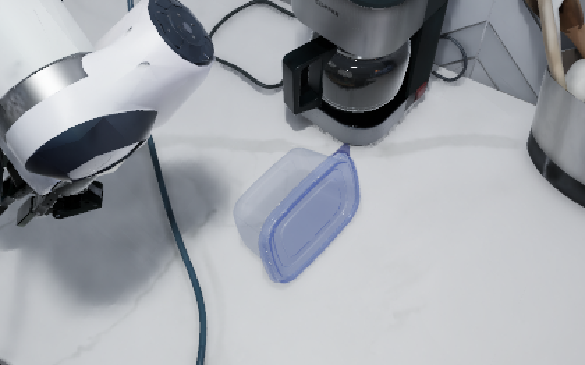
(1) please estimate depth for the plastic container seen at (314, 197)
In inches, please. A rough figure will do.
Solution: 34in
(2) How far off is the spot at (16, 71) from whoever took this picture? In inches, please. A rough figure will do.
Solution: 21in
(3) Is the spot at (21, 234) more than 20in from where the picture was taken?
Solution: Yes
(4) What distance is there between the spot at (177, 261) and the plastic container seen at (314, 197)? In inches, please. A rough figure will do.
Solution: 7in
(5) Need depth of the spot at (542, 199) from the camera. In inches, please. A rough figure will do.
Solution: 38in
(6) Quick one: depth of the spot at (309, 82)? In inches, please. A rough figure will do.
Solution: 38in
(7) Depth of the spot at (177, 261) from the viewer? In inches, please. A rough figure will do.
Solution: 36in
